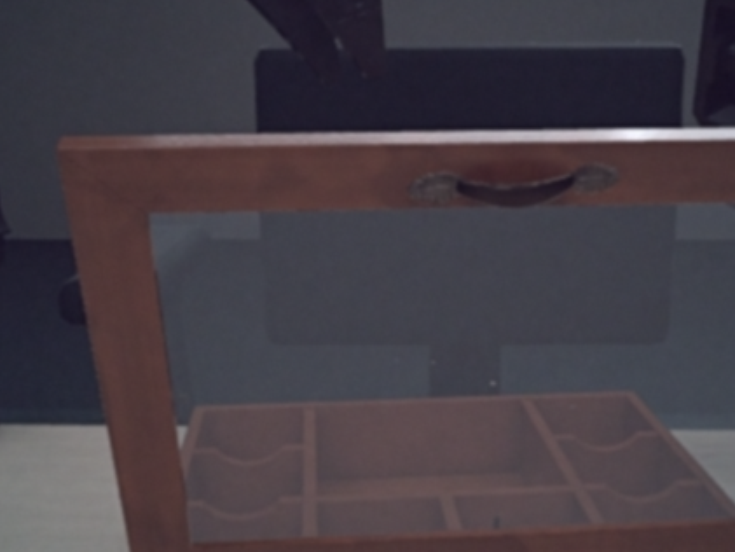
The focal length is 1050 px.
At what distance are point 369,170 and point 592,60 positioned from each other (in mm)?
788

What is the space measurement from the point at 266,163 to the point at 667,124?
0.827m

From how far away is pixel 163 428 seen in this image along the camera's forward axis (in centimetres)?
36.2

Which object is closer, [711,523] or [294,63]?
[711,523]

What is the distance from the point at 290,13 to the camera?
0.619 m

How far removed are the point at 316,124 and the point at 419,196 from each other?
0.770 m

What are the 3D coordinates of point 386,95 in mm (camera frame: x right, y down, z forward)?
(20, -182, 1058)

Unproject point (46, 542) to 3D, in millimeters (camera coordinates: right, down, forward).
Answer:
(-168, 140, 554)

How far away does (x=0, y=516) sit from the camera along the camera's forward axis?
1.919ft

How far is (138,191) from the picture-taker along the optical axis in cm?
30.8

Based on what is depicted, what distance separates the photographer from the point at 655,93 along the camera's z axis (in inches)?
41.16

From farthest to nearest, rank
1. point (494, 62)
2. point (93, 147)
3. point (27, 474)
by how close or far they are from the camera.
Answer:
1. point (494, 62)
2. point (27, 474)
3. point (93, 147)

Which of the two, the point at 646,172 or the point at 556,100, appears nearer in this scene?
the point at 646,172

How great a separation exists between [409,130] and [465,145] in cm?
76.7

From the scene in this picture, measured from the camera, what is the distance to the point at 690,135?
12.25 inches

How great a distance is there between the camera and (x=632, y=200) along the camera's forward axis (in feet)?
1.047

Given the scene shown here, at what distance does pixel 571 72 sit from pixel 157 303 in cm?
79.2

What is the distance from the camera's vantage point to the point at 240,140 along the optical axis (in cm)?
30.5

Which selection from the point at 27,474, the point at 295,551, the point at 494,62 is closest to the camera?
the point at 295,551

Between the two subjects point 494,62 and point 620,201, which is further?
point 494,62

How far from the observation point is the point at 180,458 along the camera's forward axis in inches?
14.70

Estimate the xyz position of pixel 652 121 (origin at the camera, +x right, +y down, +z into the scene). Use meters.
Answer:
(0.288, -0.157, 1.052)

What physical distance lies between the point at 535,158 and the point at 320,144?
0.064 m
